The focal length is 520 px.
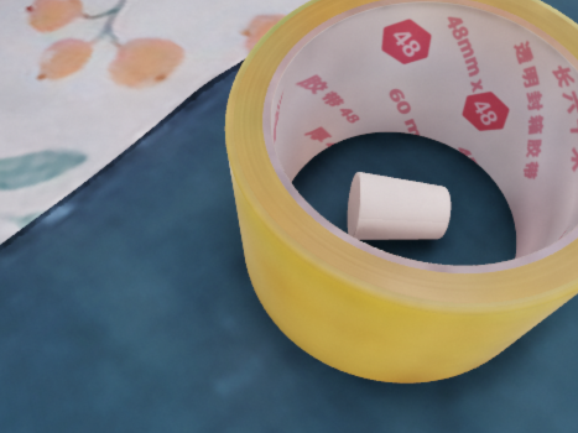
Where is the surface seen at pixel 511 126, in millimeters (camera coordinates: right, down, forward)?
(67, -26, 157)

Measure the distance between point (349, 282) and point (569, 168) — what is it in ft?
0.24

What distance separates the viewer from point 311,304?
117mm

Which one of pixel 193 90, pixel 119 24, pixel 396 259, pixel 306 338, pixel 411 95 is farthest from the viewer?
pixel 119 24

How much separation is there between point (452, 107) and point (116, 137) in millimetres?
113

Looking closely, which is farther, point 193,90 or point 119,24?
point 119,24

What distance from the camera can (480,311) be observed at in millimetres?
97

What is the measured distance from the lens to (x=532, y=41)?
137 millimetres

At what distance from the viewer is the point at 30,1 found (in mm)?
223

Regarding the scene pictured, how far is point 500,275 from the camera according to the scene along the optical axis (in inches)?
3.96

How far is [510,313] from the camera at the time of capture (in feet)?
0.32

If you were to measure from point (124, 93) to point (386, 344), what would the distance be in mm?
136

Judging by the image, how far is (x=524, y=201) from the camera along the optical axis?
15.9 cm

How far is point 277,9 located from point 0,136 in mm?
115

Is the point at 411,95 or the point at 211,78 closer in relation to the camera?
the point at 411,95

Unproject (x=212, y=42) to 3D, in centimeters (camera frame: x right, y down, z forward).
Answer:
(-2.9, -6.6, 21.0)

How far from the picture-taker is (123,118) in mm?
191
